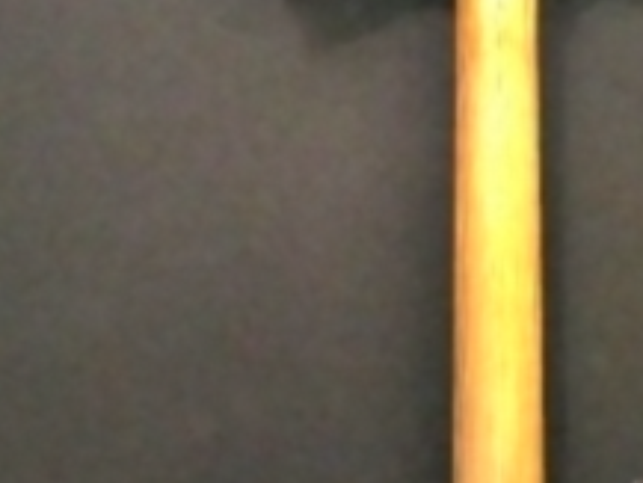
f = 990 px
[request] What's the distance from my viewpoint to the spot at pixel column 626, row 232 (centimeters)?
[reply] approximately 17.7 cm
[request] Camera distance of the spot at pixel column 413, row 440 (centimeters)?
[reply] approximately 17.7 cm
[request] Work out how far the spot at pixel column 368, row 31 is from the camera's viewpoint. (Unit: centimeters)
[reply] approximately 19.1 cm
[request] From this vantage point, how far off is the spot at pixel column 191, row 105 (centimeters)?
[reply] approximately 19.4 cm
